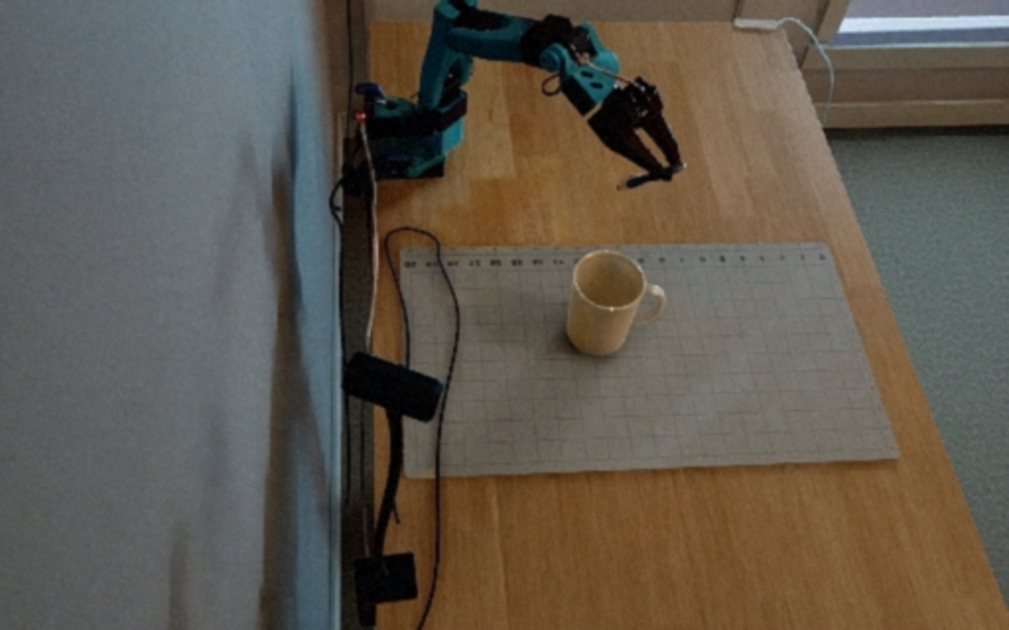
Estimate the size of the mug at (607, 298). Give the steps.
True size ≈ 11.2 cm
Edges: (569, 337), (639, 267)
Size in pixels = √((639 − 569)² + (337 − 267)²) = 99 px
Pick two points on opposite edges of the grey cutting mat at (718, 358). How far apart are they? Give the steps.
True size ≈ 47.4 cm
Edges: (455, 362), (866, 357)
Size in pixels = √((866 − 455)² + (362 − 357)²) = 411 px
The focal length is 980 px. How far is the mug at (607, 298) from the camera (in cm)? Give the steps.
Distance from the camera = focal length × true size ÷ size in pixels = 980 × 11.2 ÷ 99 = 110.9 cm
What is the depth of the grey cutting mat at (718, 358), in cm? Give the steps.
Distance from the camera = focal length × true size ÷ size in pixels = 980 × 47.4 ÷ 411 = 113.0 cm
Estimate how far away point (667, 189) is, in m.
1.271
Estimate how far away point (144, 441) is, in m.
0.561
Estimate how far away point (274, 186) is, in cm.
119.9
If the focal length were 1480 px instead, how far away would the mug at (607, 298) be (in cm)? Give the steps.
Distance from the camera = focal length × true size ÷ size in pixels = 1480 × 11.2 ÷ 99 = 167.4 cm
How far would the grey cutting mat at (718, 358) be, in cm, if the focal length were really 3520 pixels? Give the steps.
Distance from the camera = focal length × true size ÷ size in pixels = 3520 × 47.4 ÷ 411 = 406.0 cm
